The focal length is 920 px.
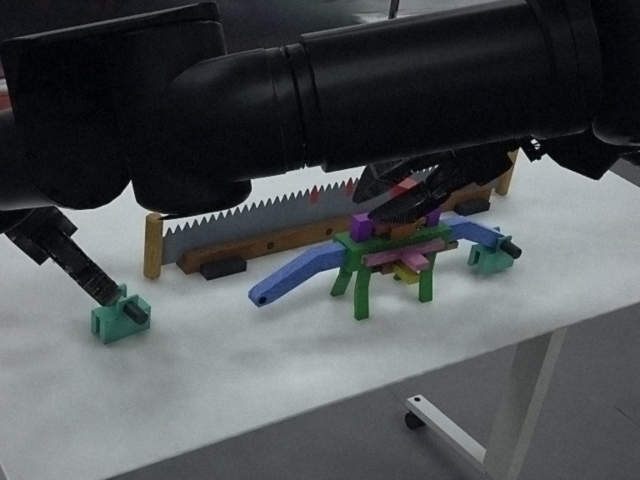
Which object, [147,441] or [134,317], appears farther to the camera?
[134,317]

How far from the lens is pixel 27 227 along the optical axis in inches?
34.66

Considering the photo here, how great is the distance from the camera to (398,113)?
1.724 ft

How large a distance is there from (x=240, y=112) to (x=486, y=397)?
1.936 meters

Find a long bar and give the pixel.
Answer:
(208, 241)

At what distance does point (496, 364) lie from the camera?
8.088 feet

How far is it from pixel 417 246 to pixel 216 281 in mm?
268

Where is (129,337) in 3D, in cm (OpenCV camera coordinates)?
(-22.4, 11.4, 107.7)

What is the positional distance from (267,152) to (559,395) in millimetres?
2014

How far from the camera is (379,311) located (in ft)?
3.914

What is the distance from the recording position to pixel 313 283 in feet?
4.032

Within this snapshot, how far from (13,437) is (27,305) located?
0.750ft

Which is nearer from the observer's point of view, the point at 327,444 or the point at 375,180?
the point at 375,180

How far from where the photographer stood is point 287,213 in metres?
1.274

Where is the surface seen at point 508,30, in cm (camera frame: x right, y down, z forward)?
(10.9, -12.1, 53.0)

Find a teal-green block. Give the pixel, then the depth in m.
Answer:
(497, 262), 1.299 m

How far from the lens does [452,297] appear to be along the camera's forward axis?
4.082 feet

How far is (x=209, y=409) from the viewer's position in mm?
986

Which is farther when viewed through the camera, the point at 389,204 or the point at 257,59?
the point at 389,204
